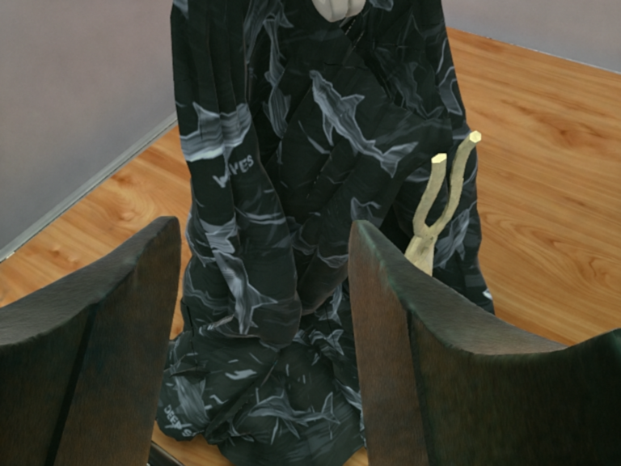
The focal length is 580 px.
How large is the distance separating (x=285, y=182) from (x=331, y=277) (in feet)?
0.24

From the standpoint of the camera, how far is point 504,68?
0.79 metres

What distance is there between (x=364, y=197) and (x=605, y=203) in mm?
415

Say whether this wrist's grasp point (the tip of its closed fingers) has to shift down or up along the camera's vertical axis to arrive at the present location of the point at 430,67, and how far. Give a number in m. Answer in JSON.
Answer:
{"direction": "up", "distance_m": 0.078}

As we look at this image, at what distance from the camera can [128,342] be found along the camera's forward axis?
104mm

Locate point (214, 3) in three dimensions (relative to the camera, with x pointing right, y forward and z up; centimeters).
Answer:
(-4.6, 27.6, 11.0)

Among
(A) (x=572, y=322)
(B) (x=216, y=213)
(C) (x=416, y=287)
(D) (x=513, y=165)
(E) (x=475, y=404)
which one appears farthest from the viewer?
(D) (x=513, y=165)

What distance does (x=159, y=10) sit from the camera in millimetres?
731

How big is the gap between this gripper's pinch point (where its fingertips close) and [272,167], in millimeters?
235

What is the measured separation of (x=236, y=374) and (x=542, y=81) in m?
0.58

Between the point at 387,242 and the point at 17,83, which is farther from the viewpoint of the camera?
the point at 17,83

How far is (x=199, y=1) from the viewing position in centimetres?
27.2

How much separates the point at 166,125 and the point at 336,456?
52.5cm

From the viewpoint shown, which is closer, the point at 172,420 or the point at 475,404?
the point at 475,404

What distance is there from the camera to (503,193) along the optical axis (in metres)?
0.63

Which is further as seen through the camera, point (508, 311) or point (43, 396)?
point (508, 311)

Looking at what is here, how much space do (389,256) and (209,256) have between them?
333mm

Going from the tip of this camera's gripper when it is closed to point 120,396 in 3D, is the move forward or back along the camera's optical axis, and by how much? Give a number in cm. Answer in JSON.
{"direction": "back", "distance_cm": 4.1}

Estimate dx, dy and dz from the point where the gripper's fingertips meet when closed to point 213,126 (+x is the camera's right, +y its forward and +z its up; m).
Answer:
(-0.040, 0.162, 0.051)

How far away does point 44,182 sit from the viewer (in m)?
0.69

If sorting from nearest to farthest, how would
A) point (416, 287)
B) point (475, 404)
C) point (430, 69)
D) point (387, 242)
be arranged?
point (475, 404) < point (416, 287) < point (387, 242) < point (430, 69)

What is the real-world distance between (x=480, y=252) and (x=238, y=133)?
1.133ft

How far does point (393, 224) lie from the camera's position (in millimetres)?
466

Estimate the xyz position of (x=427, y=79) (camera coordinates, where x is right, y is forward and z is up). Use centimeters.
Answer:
(6.0, 29.6, 7.9)

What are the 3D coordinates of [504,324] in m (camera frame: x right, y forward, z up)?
(0.028, 0.083, -0.013)

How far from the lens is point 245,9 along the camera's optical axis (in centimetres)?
29.2

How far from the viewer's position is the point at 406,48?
0.30 meters
